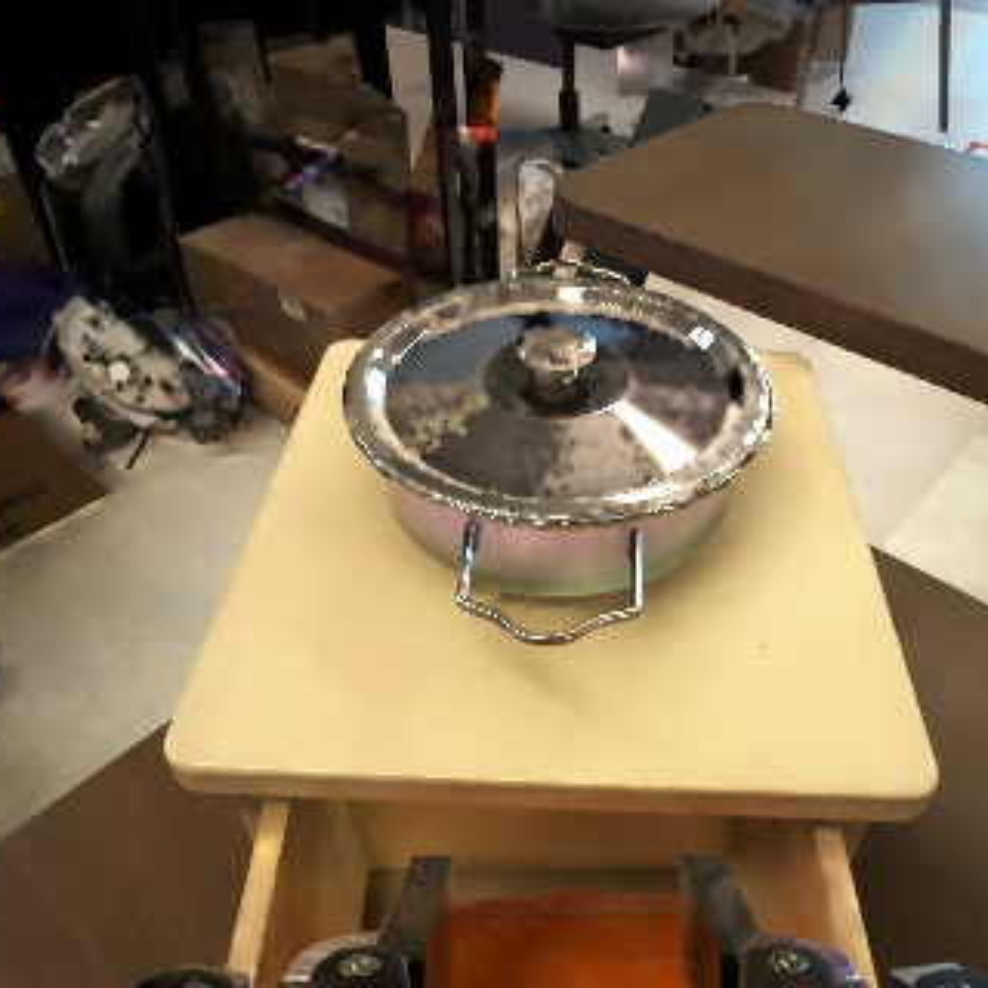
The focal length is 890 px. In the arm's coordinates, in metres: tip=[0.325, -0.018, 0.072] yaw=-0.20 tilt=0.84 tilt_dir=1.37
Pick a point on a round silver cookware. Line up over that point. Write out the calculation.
Round silver cookware: pixel (566, 365)
Going straight down, the gripper lands at: (566, 955)
Offset right in the picture ≈ 0.000 m
Offset up in the picture ≈ 0.098 m
Picture right, in the arm's axes = (cos(yaw), sin(yaw)) = (cos(-0.20), sin(-0.20)) = (0.980, -0.199)
Picture up, in the arm's axes = (-sin(yaw), cos(yaw)) = (0.199, 0.980)
Move = offset right · picture right + offset up · picture up = 0.000 · (0.980, -0.199) + 0.098 · (0.199, 0.980) = (0.020, 0.096) m
New position = tip + move = (0.325, -0.018) + (0.020, 0.096) = (0.345, 0.078) m
Length of the move = √(0.020² + 0.096²) = 0.098 m
Lined up before moving (within 0.02 m)? 0.098 ≥ 0.02, so no
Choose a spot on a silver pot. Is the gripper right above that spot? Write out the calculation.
Silver pot: pixel (514, 544)
Going straight down, the gripper lands at: (566, 955)
Offset right in the picture ≈ -0.012 m
Offset up in the picture ≈ 0.062 m
Picture right, in the arm's axes = (cos(yaw), sin(yaw)) = (cos(-0.20), sin(-0.20)) = (0.980, -0.199)
Picture up, in the arm's axes = (-sin(yaw), cos(yaw)) = (0.199, 0.980)
Move = offset right · picture right + offset up · picture up = -0.012 · (0.980, -0.199) + 0.062 · (0.199, 0.980) = (0.001, 0.063) m
New position = tip + move = (0.325, -0.018) + (0.001, 0.063) = (0.326, 0.045) m
Length of the move = √(0.001² + 0.063²) = 0.063 m
Lined up (within 0.02 m)? 0.063 ≥ 0.02, so no
